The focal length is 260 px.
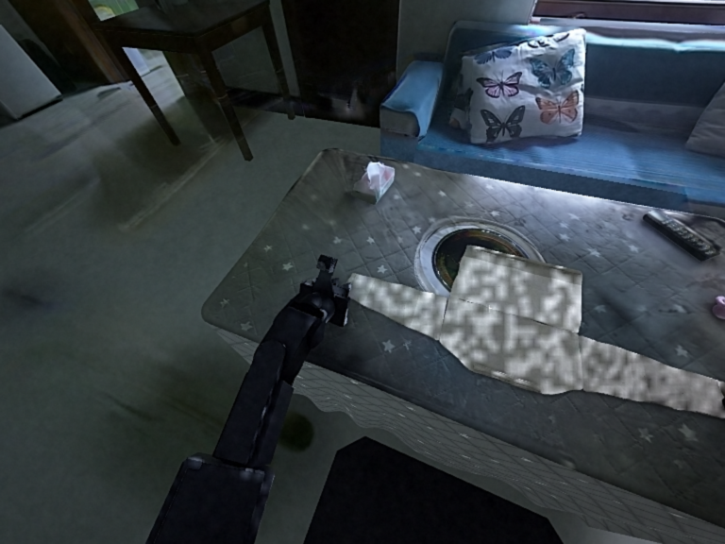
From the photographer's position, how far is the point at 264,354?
1.239 ft

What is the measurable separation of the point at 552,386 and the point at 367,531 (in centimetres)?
57.4

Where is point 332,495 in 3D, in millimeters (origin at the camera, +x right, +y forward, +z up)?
(-78, 693, -584)

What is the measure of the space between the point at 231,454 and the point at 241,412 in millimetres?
45

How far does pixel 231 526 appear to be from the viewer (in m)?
0.283

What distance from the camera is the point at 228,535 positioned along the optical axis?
0.279 metres

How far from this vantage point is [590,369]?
0.475m

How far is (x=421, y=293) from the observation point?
22.70 inches

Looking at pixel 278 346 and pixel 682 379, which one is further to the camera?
pixel 682 379

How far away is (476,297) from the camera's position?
56.7 cm

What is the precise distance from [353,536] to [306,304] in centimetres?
62.6

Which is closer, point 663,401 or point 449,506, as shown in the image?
point 663,401

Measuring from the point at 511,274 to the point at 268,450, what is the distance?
1.864 feet

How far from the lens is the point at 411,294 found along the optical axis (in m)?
0.576

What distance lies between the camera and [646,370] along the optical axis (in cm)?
46.9

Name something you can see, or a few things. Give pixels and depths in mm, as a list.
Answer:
- cream folded cloth (545, 289): 570 mm
- black remote control (679, 234): 624 mm

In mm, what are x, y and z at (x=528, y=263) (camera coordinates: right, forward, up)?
(381, 610, 18)

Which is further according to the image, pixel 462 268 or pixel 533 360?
pixel 462 268
